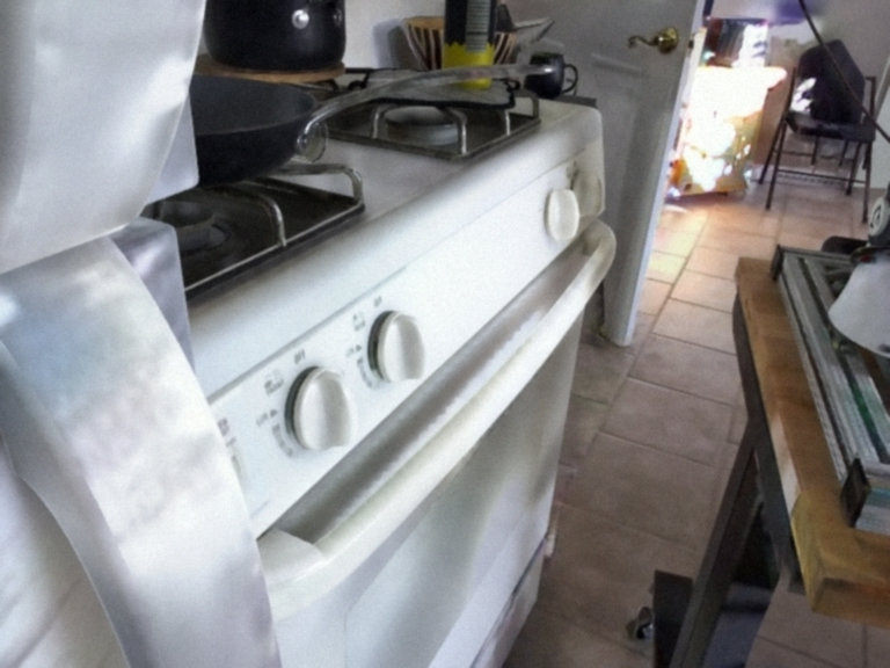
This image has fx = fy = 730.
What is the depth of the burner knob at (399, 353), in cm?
51.7
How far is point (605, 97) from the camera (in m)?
2.10
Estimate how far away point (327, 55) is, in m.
0.84
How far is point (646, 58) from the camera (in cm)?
195.1
